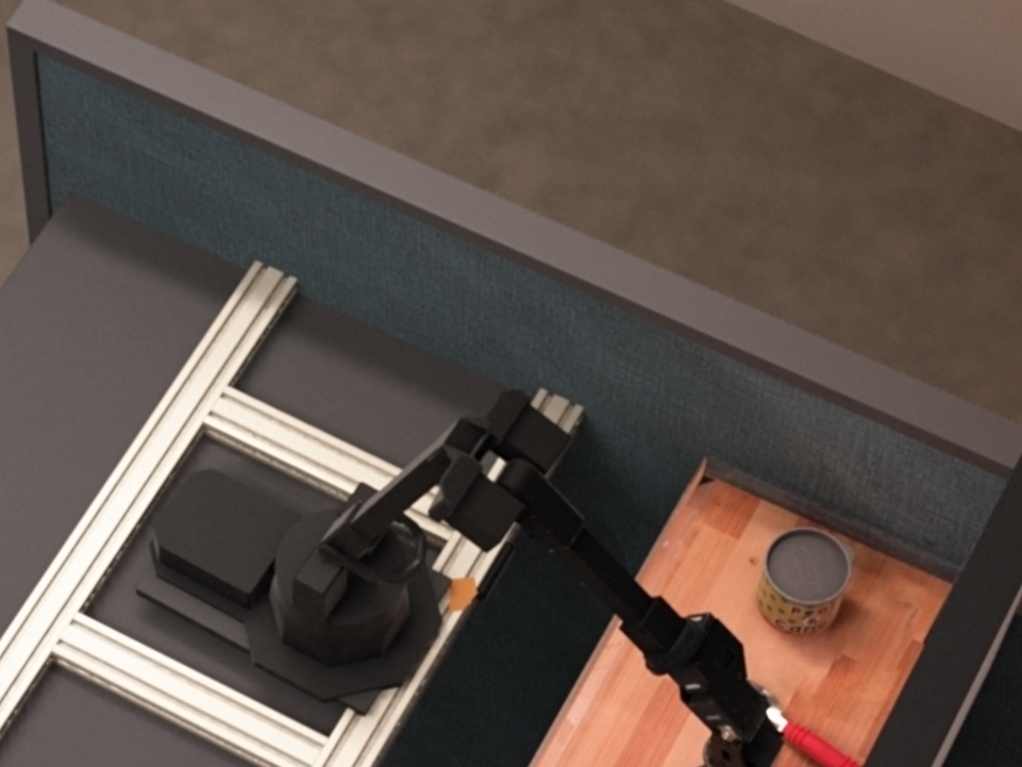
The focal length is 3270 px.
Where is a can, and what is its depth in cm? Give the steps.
Position in the image: (802, 557)
Endpoints: (790, 635), (816, 528)
Size in the image = √((816 - 790)² + (635 - 528)²) = 110 px
True size ≈ 8.8 cm
Depth = focal length · true size / size in the image = 3270 · 8.8 / 110 = 261.6 cm
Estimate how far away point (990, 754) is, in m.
2.84
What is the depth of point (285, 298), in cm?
273.6
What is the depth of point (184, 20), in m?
3.99
